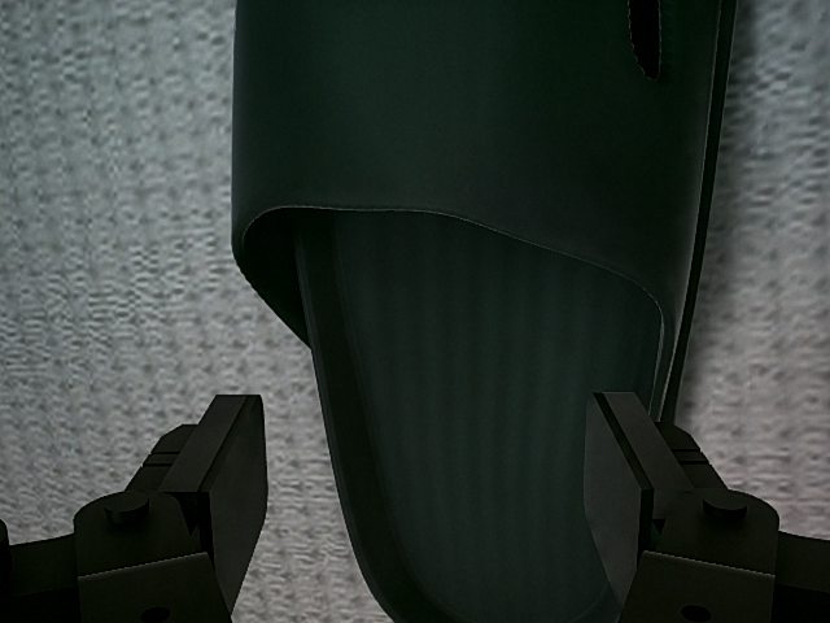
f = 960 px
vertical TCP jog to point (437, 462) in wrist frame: 55 mm down.
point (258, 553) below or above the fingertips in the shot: Below.
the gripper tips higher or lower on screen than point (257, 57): Lower.
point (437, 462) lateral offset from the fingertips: 4 mm right.
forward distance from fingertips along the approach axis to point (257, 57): 81 mm.
